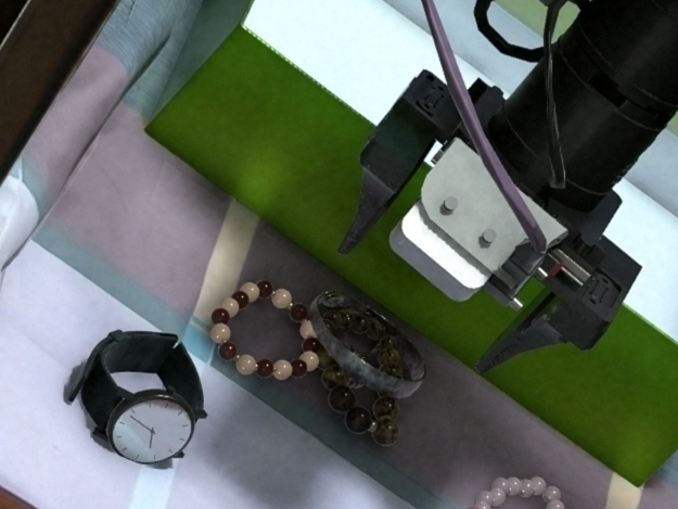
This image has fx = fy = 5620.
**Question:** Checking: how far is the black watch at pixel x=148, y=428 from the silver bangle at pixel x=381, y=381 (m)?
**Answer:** 0.16

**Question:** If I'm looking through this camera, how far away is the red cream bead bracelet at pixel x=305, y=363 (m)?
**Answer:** 2.39

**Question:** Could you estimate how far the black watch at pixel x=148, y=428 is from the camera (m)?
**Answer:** 2.28

